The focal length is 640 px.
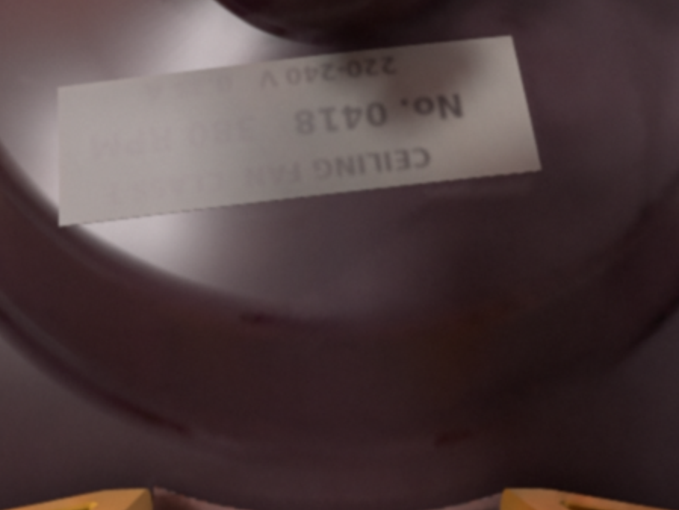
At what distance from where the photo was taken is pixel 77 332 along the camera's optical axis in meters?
0.082

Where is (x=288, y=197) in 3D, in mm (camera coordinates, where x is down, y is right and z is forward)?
(-7, -6, 72)

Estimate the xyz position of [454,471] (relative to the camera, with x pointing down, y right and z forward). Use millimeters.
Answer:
(27, 14, 87)

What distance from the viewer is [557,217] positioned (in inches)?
2.93

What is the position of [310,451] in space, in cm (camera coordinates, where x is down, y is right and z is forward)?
(2.5, -0.4, 8.7)

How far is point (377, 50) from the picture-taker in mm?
75

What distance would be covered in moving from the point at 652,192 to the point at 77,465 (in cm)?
7.9

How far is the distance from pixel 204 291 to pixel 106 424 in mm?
28

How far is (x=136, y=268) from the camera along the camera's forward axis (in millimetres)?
71

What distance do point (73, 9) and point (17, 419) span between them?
5.4 centimetres

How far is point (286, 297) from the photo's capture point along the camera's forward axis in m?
0.071

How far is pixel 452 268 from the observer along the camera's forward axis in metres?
0.073

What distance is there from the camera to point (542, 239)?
7.4cm

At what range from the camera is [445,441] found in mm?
88

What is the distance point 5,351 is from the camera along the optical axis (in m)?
0.087
